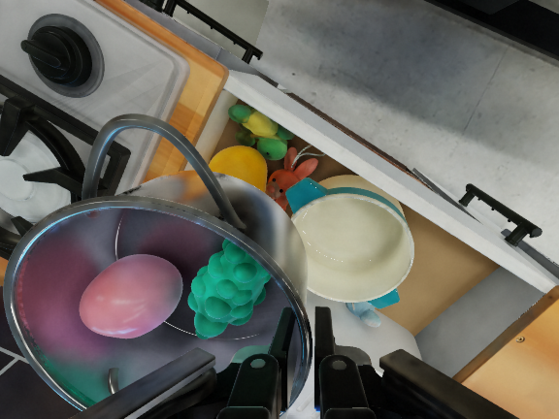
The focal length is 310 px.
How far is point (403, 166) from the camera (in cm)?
74.9
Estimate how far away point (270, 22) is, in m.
0.707
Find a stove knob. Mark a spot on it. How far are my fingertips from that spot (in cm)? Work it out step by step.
Where the fingertips would meet: pixel (305, 323), depth ≈ 14.0 cm
Stove knob: pixel (48, 47), depth ≈ 18.9 cm
Forward = object depth − fingertip depth = 18.9 − 14.0 = 4.9 cm
Right of the fingertips ≈ -15.8 cm
Down from the fingertips ≈ -15.2 cm
Straight-line distance = √(forward² + right² + down²) = √(4.9² + (-15.8)² + (-15.2)²) = 22.5 cm
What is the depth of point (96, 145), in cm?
10.2
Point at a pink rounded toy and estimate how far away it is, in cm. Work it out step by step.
Pixel: (134, 301)
Edge pixels: (103, 269), (159, 324)
Apparent span = √((159 − 103)² + (324 − 269)²) = 78 px
True span ≈ 3.9 cm
Distance = focal length × true span / apparent span = 310 × 3.9 / 78 = 15.5 cm
